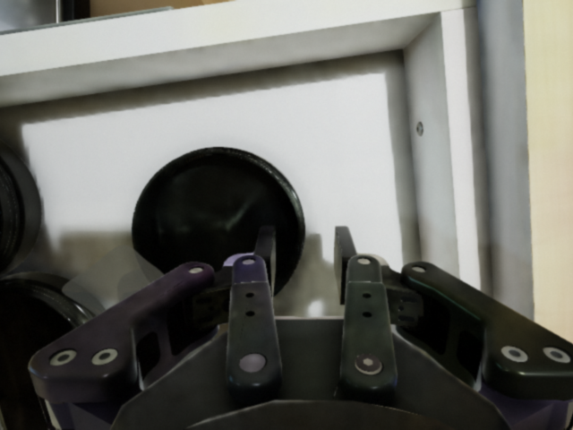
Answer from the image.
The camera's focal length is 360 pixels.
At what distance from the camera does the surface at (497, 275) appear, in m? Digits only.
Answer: 0.164
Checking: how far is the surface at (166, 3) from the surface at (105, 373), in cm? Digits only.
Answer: 52.7
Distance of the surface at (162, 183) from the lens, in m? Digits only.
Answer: 0.210
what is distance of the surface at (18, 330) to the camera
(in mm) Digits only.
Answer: 233
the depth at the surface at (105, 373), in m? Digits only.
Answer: 0.083
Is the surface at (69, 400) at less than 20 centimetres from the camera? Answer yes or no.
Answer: Yes
